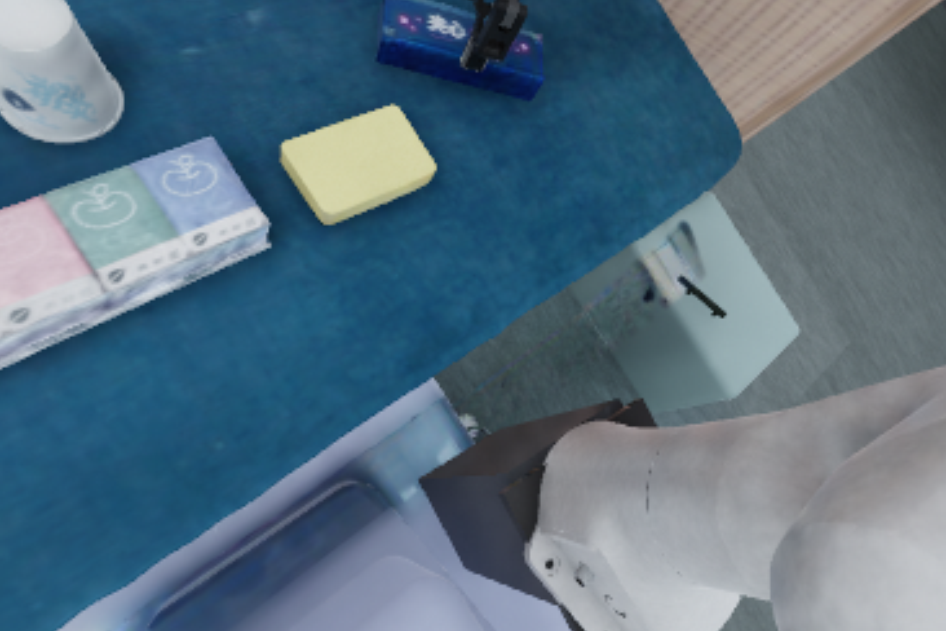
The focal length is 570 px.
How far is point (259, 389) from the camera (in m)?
0.428
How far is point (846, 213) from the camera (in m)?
2.078
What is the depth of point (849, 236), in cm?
205.0
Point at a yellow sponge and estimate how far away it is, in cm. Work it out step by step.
Position in the image: (373, 148)
Edge pixels: (297, 187), (418, 139)
Span in pixels = √((418 - 297)² + (187 - 139)²) = 130 px
True span ≈ 11.2 cm
Depth = focal length × true span / span in pixels = 570 × 11.2 / 130 = 49.1 cm
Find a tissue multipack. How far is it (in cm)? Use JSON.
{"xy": [71, 262], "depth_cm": 36.1}
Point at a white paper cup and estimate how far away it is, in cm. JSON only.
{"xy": [65, 81], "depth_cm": 37.3}
